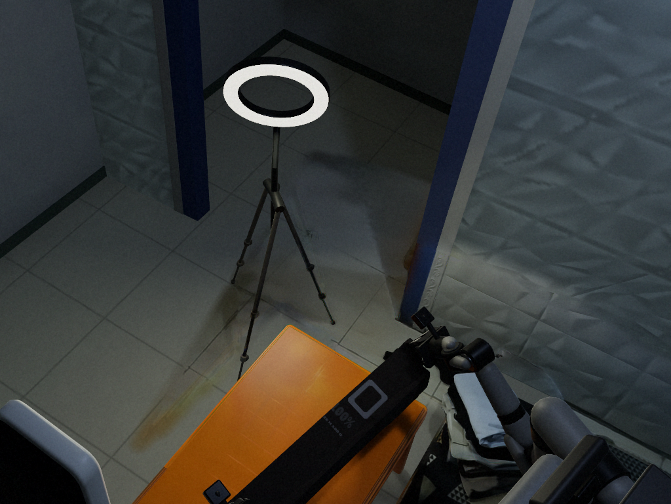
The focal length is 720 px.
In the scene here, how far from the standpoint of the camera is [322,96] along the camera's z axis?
1.89 meters

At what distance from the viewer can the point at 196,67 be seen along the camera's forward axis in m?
2.52

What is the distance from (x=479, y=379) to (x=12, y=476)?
1.00 m

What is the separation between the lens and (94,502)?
1.12 metres

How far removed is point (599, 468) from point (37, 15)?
2243mm

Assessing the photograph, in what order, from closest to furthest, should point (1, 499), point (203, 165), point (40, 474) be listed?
point (40, 474)
point (1, 499)
point (203, 165)

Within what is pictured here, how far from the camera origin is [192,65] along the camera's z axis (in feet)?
8.19

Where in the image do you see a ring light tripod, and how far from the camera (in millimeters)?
(234, 96), 1911 millimeters

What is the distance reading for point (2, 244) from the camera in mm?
2829

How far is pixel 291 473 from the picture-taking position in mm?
1679

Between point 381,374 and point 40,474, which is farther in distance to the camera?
point 381,374

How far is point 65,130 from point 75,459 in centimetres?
203.9

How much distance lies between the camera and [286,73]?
180.8 centimetres

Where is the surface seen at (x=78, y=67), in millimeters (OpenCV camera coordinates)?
(-981, -703, 2738)

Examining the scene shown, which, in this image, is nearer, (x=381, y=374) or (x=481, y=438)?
(x=381, y=374)

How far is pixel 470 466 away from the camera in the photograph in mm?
2273

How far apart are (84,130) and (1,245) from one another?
56.0 cm

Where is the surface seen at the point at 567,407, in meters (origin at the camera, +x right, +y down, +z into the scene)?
(0.458, 0.308, 1.416)
